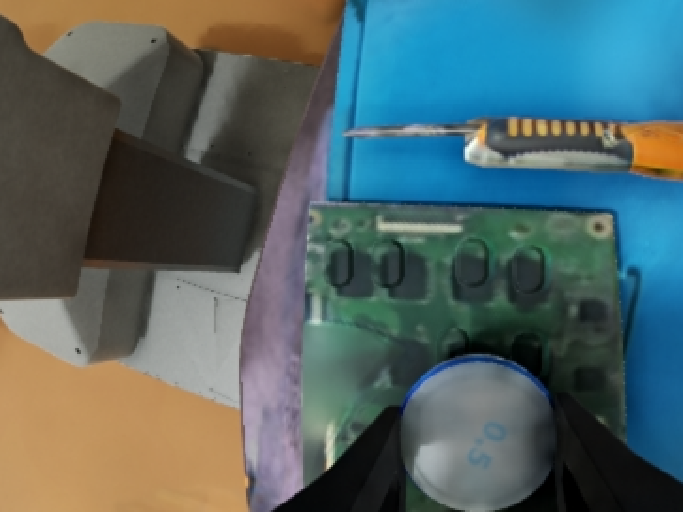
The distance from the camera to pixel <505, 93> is 5.1 in.
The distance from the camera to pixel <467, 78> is 5.2 in.
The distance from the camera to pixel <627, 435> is 4.6 in.
